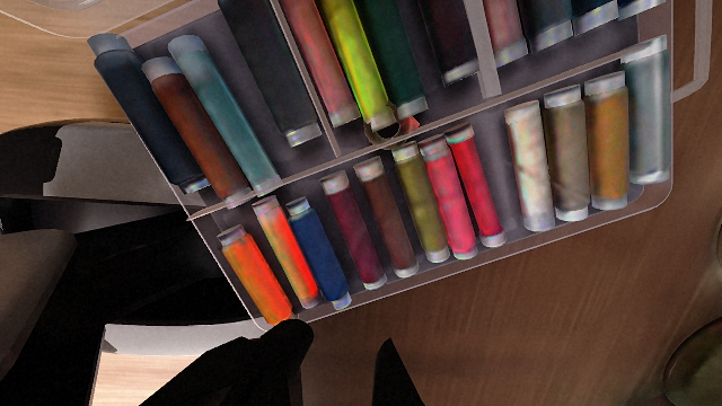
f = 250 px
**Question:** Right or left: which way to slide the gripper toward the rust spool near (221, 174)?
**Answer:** left

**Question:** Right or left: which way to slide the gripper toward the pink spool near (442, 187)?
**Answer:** right

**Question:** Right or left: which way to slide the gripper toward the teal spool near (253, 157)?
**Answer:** left

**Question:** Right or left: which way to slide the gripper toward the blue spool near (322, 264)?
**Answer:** left

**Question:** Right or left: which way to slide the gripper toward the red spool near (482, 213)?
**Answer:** right

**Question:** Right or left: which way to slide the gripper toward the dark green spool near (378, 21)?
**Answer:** right

